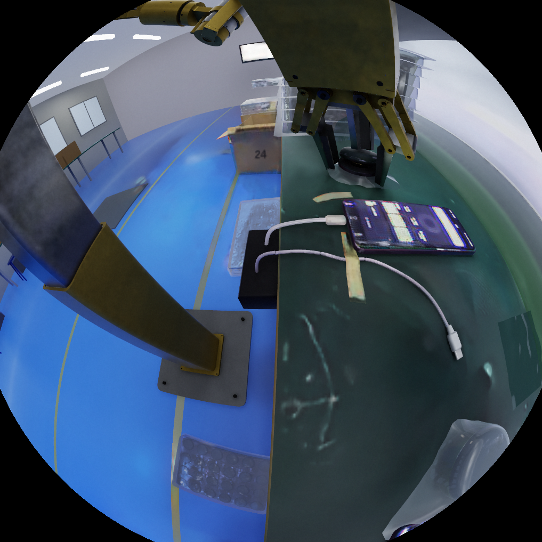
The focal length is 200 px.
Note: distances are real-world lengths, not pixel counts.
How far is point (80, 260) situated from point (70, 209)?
9.0cm

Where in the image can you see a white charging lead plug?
[455, 339]

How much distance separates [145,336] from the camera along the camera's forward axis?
0.402m

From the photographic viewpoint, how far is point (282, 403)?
0.107 metres

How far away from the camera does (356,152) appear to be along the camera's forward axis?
0.649ft

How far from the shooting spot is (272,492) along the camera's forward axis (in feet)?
0.231

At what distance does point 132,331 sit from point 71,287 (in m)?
0.181

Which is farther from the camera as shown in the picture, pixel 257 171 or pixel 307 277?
pixel 257 171

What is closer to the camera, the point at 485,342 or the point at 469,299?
the point at 485,342

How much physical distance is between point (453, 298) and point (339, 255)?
114 millimetres

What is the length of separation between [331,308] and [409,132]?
177 mm

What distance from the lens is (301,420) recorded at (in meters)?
0.099

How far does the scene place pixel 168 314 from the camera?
50.6 centimetres

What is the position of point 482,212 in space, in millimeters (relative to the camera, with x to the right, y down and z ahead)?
(325, -89, 181)

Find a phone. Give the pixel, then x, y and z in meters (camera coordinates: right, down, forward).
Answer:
[441,234], at (0.175, -0.037, 0.156)

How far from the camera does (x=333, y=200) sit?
209 mm

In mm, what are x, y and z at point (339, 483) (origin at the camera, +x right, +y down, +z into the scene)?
(41, 128, 69)

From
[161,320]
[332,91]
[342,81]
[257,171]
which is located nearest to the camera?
[342,81]

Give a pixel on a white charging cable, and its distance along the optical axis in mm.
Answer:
(430,297), 127 mm

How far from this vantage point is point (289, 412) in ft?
0.338
